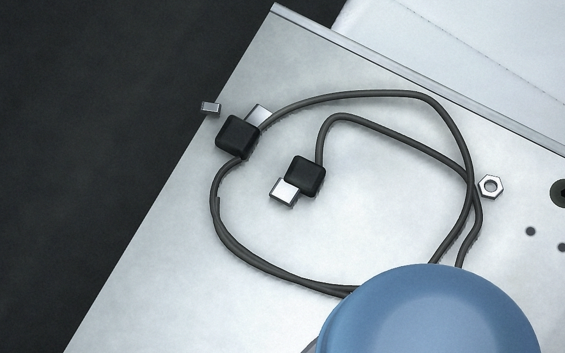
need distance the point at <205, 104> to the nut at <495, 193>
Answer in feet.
0.5 ft
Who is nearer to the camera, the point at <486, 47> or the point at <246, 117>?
The point at <246, 117>
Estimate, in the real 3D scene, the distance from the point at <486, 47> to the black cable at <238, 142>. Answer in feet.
1.0 ft
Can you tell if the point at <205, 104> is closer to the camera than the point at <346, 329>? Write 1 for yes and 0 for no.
0
